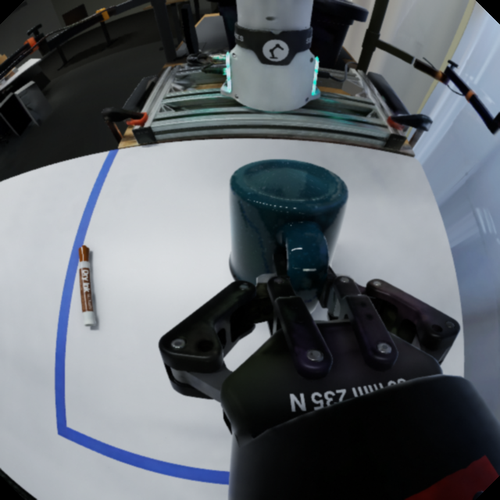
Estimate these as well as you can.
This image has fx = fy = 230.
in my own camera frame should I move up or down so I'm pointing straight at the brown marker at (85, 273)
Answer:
Down
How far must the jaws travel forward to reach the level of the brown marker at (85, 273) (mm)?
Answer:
Approximately 86 mm
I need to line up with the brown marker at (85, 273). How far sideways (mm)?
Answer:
266 mm left
